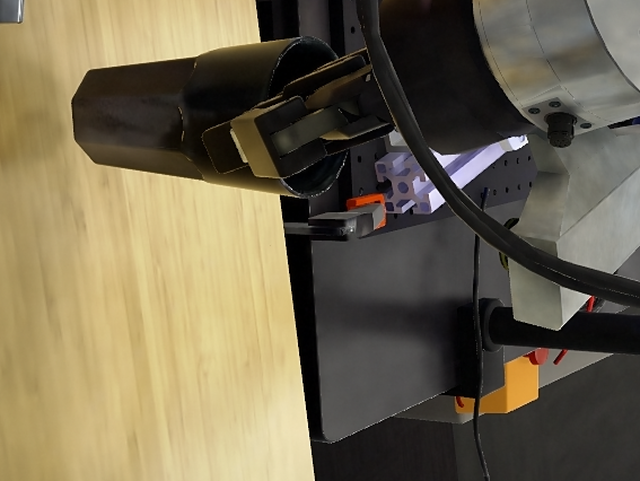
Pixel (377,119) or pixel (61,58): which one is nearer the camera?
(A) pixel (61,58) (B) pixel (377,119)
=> B
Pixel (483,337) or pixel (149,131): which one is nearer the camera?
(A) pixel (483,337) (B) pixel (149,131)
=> B
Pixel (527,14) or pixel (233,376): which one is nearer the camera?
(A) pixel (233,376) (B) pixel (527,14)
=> B
